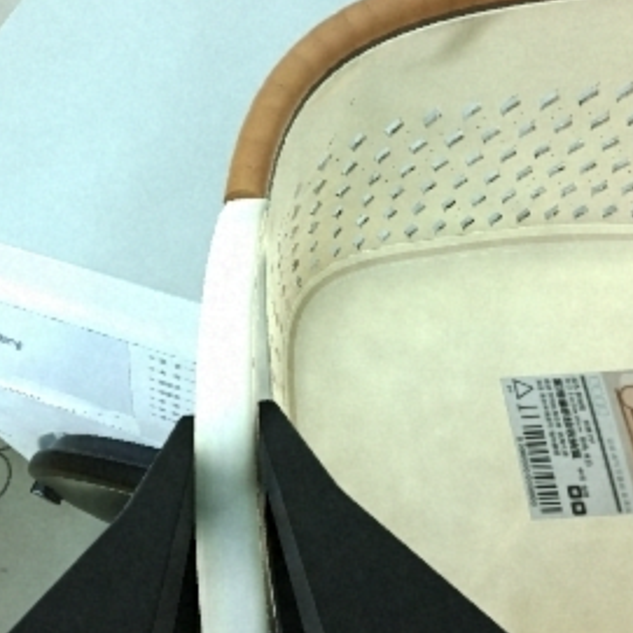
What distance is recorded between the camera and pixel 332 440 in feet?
0.862

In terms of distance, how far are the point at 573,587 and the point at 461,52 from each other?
0.201m

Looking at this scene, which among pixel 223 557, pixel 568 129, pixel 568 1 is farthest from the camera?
pixel 568 129

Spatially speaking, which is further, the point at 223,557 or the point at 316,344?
the point at 316,344

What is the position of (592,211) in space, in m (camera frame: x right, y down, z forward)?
(0.114, -0.049, 0.284)

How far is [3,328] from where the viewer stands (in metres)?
0.353

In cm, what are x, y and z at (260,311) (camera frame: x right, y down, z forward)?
(-1.5, -0.2, 14.0)

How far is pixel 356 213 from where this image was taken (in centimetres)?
24.3

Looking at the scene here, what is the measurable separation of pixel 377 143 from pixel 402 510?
0.474ft

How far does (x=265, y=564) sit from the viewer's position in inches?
3.91

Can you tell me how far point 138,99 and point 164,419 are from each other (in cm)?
22.4

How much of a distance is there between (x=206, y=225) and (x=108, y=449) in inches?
8.95

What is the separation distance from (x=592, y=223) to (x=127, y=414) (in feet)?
0.960

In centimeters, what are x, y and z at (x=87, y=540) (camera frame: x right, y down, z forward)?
(-41.2, 38.3, 105.3)

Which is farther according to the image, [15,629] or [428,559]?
[428,559]

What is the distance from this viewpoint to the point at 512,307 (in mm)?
284

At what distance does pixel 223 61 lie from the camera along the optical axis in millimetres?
424

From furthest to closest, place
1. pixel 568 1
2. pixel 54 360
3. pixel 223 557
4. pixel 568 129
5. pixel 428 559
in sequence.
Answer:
pixel 54 360 → pixel 428 559 → pixel 568 129 → pixel 568 1 → pixel 223 557

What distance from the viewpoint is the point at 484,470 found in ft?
0.867

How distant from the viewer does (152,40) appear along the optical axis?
0.426 meters

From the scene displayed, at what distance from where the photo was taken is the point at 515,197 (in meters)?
0.265

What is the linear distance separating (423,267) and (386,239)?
0.025 meters

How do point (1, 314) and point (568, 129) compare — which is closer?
point (568, 129)
